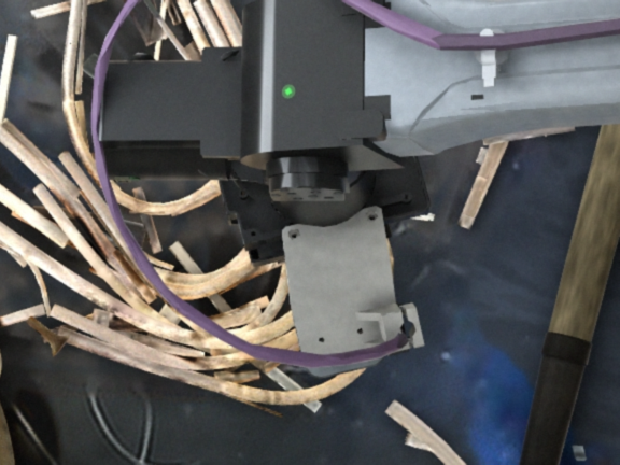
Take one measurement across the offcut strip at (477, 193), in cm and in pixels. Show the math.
Actual size: about 5.6 cm
Edge pixels: (463, 227), (499, 143)
Size in the image = sqrt((499 - 463)^2 + (227 - 143)^2) = 91 px
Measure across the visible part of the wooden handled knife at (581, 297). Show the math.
Actual size: about 2.6 cm
Edge pixels: (557, 291), (601, 302)
Size in the image = sqrt((601 - 557)^2 + (302 - 291)^2) = 45 px
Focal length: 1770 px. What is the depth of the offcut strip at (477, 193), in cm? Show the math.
Distance = focal length * actual size / size in the image = 1770 * 5.6 / 91 = 108.9 cm
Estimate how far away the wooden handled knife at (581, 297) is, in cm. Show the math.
Distance = focal length * actual size / size in the image = 1770 * 2.6 / 45 = 102.3 cm
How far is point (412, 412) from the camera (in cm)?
106.4
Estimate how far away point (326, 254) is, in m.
0.89
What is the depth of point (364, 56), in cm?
71.8
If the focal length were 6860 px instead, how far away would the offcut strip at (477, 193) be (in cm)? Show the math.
Distance = focal length * actual size / size in the image = 6860 * 5.6 / 91 = 422.2 cm
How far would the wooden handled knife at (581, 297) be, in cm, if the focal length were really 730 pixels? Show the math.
Distance = focal length * actual size / size in the image = 730 * 2.6 / 45 = 42.2 cm
